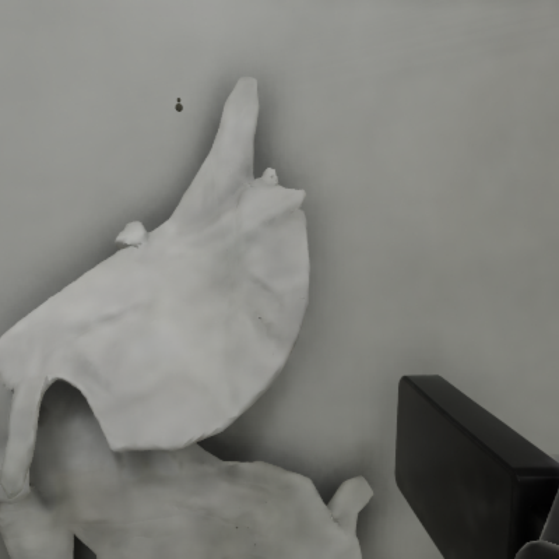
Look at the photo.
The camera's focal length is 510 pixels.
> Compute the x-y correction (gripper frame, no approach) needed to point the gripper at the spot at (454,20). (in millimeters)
right: 64 millimeters and up: 83 millimeters
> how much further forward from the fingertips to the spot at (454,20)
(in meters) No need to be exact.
about 0.02 meters
